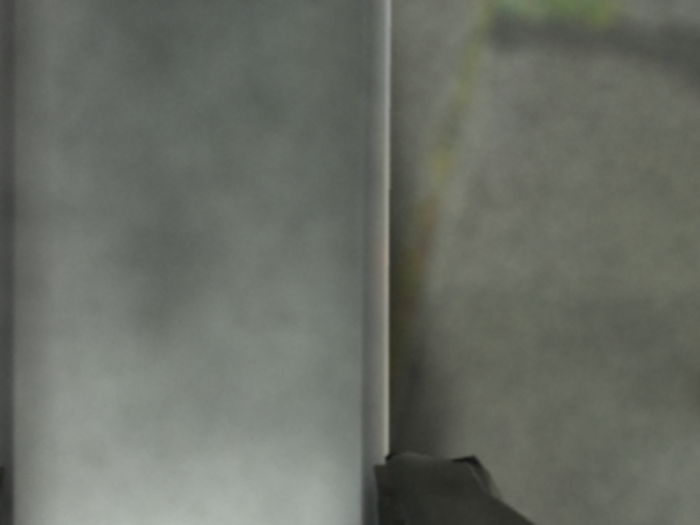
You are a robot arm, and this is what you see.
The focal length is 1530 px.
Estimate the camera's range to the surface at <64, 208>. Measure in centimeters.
7.4 centimeters

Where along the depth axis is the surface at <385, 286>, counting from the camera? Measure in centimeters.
7.6 centimeters

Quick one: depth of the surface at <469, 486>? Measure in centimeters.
7.0 centimeters

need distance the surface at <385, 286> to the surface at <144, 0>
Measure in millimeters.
19 millimeters

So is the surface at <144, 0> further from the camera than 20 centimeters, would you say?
no

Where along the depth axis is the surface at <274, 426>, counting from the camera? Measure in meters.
0.072 meters

